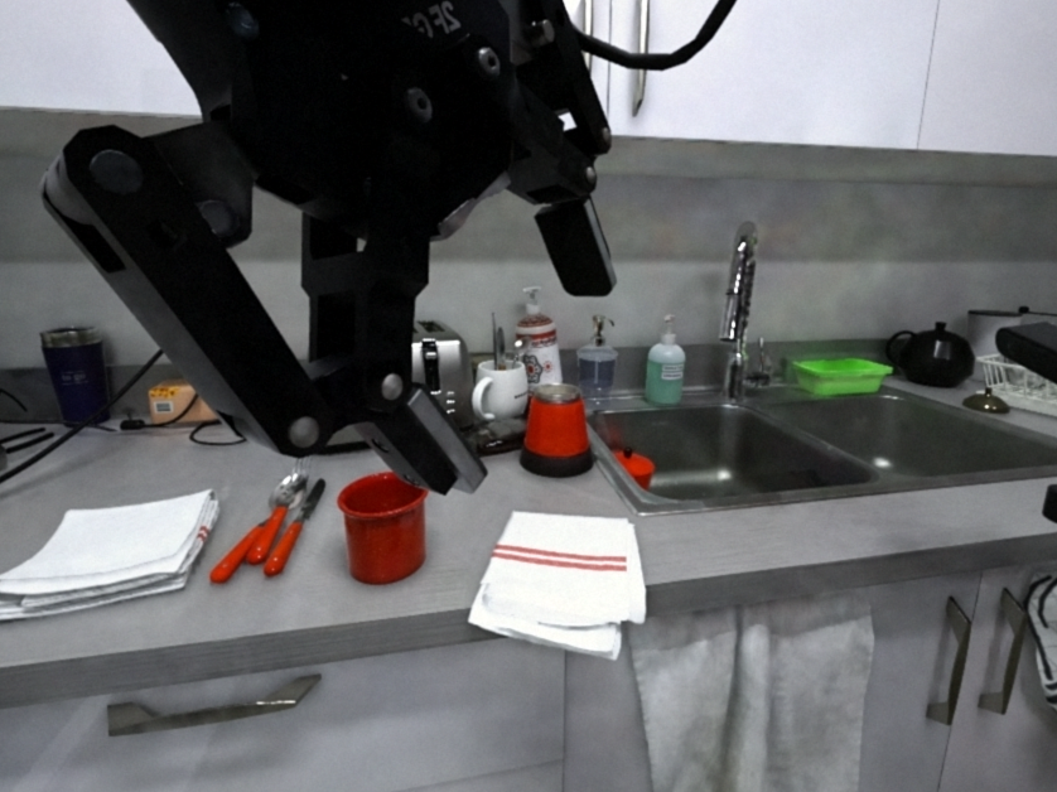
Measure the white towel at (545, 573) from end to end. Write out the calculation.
Real size ≈ 15.8 cm
Edges: (490, 561), (645, 595)
Size in pixels = √((645 - 490)² + (595 - 561)²) = 159 px
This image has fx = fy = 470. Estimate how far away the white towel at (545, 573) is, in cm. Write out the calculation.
Distance = focal length × real size / size in pixels = 470 × 15.8 / 159 = 46.7 cm
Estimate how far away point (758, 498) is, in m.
0.628
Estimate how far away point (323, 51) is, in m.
0.088
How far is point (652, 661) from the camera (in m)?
0.509
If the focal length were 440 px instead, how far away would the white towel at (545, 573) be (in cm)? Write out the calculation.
Distance = focal length × real size / size in pixels = 440 × 15.8 / 159 = 43.7 cm
